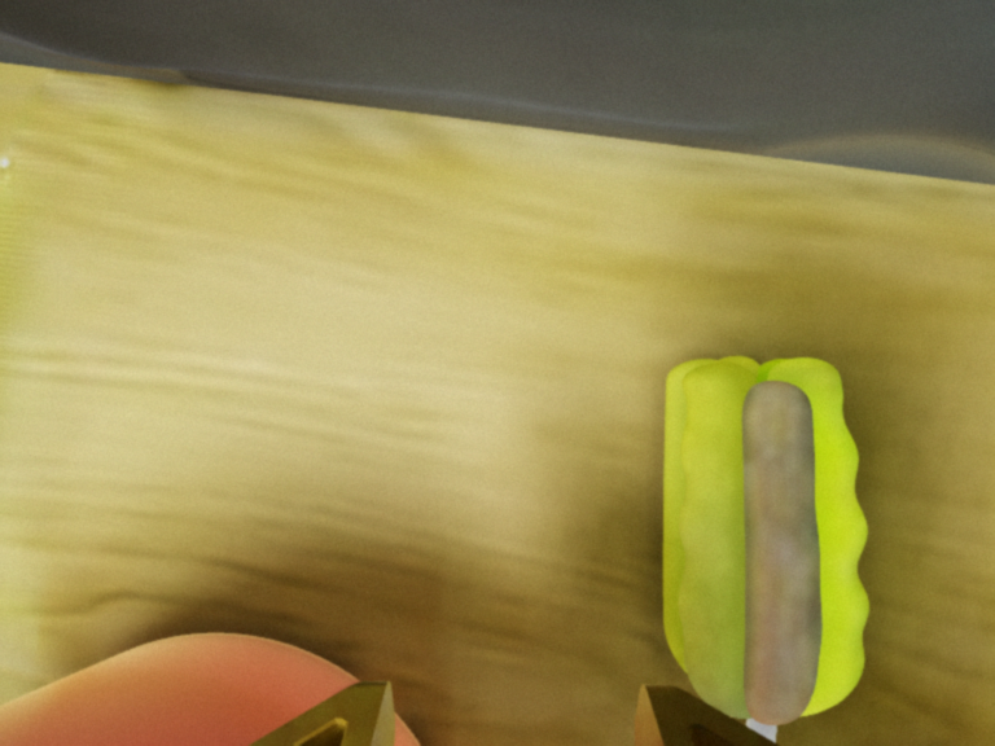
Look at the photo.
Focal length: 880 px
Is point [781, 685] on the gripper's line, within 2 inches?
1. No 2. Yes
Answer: 1.
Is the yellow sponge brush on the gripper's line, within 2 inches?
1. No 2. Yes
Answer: 1.
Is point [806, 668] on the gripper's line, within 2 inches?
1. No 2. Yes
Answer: 1.
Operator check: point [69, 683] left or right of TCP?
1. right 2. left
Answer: 2.
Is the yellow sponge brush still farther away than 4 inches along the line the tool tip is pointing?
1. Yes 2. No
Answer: 2.
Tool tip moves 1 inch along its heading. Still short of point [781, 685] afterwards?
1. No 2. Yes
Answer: 2.
